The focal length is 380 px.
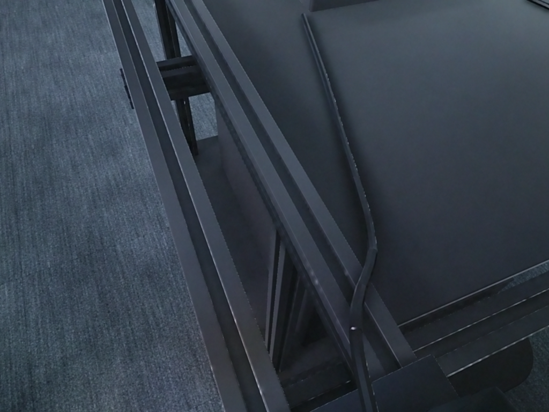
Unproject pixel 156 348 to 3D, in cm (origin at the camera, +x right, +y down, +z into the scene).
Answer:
(-29.1, 35.3, 94.0)

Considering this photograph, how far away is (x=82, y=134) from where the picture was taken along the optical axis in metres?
1.369

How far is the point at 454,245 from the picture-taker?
26.8 centimetres

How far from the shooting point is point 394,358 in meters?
0.202

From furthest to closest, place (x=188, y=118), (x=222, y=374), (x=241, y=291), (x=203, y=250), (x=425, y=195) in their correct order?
(x=188, y=118) → (x=425, y=195) → (x=203, y=250) → (x=241, y=291) → (x=222, y=374)

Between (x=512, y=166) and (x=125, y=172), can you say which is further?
(x=125, y=172)

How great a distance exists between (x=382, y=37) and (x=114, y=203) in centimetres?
100.6

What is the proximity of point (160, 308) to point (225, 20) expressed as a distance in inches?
30.76

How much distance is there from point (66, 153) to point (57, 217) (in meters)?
0.275

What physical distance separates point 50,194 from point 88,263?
305 mm

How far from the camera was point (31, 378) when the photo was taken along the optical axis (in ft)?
2.917

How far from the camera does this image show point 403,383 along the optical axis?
183mm

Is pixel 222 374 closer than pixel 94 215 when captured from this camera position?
Yes

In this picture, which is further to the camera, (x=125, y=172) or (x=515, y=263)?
(x=125, y=172)

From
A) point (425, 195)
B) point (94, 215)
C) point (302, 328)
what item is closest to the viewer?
point (425, 195)

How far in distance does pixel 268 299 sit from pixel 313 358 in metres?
0.305

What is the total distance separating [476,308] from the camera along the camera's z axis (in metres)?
0.250

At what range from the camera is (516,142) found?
13.14 inches

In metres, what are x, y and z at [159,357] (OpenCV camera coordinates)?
(-0.281, 0.369, 0.928)

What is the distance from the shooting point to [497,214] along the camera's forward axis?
28.6 centimetres

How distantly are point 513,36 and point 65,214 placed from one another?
1191 millimetres

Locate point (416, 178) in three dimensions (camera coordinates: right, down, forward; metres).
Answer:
(0.114, -0.022, 0.305)

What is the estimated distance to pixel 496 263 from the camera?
0.858ft
